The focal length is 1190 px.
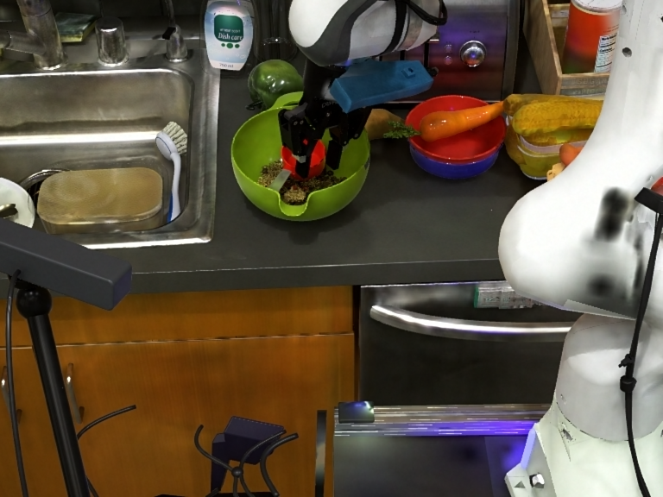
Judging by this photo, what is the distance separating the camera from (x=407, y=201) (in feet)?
5.345

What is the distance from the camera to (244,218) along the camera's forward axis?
160.8 centimetres

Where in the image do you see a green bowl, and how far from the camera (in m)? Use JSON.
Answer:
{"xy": [256, 152], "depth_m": 1.644}

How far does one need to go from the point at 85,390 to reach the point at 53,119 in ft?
1.512

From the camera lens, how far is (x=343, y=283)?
156.5 centimetres

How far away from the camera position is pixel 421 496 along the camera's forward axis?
4.212 ft

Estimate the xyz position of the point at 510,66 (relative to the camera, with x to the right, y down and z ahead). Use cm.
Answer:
(25.8, -26.2, 171.6)

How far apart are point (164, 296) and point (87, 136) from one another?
17.51 inches

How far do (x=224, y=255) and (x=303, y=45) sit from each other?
1.192 ft

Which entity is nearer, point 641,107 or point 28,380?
point 641,107

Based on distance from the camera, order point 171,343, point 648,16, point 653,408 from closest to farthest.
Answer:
point 648,16
point 653,408
point 171,343

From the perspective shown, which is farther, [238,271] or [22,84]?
[22,84]

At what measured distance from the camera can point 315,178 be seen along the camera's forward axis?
1.625 metres

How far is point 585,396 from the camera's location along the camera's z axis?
1127 millimetres

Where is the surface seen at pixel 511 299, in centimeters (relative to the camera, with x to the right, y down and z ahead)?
(23.9, 6.8, 158.2)

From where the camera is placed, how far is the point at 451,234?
1.581m

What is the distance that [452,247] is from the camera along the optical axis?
5.128ft

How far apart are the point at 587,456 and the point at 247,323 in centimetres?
60.9
